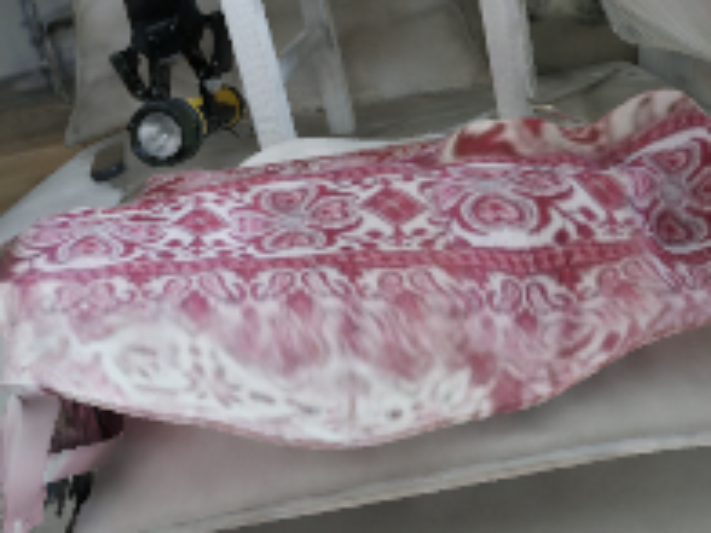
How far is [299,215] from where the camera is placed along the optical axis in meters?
0.39

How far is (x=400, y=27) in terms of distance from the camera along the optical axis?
1.16 m

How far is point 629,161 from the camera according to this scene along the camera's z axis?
41.6 centimetres

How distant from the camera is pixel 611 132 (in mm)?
422

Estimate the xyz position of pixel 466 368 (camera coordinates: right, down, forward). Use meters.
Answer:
(0.044, 0.041, 0.362)

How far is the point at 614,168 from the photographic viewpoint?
1.328 feet

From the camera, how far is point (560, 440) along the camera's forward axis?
0.39 m

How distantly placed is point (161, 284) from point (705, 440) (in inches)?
9.33

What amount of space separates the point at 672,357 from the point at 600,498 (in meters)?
0.10

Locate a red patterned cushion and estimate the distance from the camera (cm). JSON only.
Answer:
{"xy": [640, 222], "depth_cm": 39.5}

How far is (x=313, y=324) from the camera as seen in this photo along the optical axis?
0.35 m

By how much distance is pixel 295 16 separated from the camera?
1.14m

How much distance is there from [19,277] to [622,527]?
311 millimetres

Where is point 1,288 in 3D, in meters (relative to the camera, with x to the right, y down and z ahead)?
(-0.139, 0.008, 0.339)
